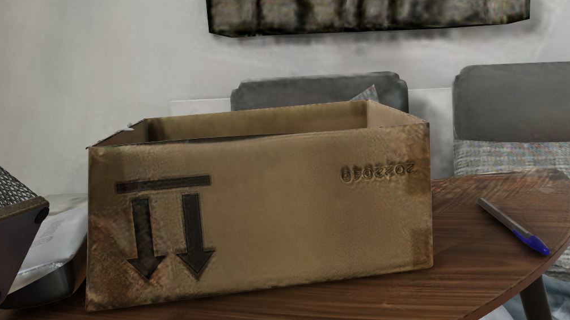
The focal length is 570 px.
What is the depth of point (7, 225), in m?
0.278
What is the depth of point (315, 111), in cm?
58.3
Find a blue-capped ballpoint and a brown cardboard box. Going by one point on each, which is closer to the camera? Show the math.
Blue-capped ballpoint: pixel (503, 218), depth ≈ 49.1 cm
Brown cardboard box: pixel (255, 221), depth ≈ 38.5 cm
Comparison: 38.5 < 49.1
Closer: brown cardboard box
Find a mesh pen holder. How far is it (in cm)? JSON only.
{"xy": [8, 254], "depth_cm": 29.3}
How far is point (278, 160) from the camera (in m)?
0.384
